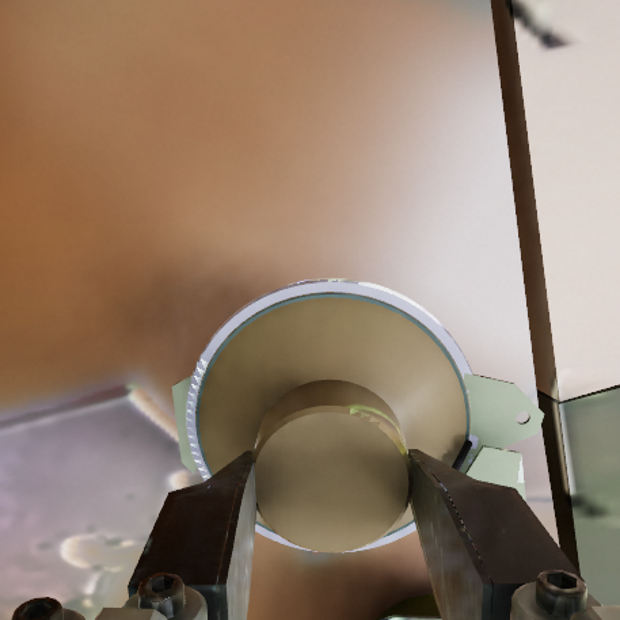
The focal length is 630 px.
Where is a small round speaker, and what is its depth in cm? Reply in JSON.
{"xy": [328, 373], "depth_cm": 13.7}
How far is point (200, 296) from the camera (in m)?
0.194
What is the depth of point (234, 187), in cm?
18.8
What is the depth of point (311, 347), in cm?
13.9
